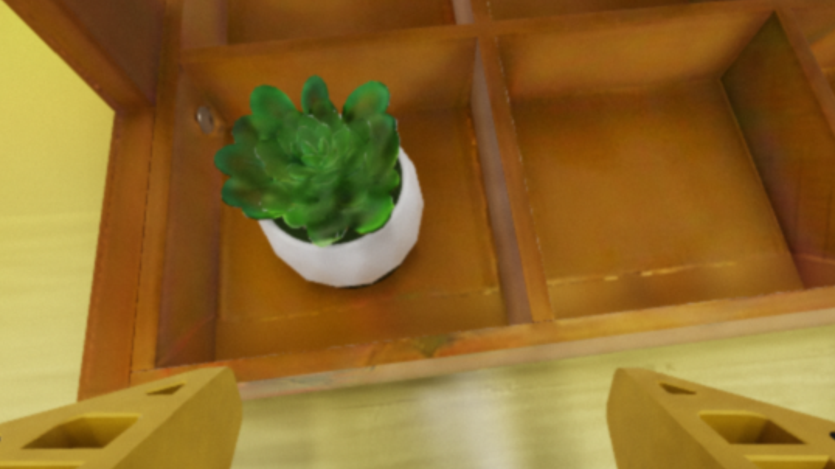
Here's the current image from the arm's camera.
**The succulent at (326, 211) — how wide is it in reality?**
2.3 inches

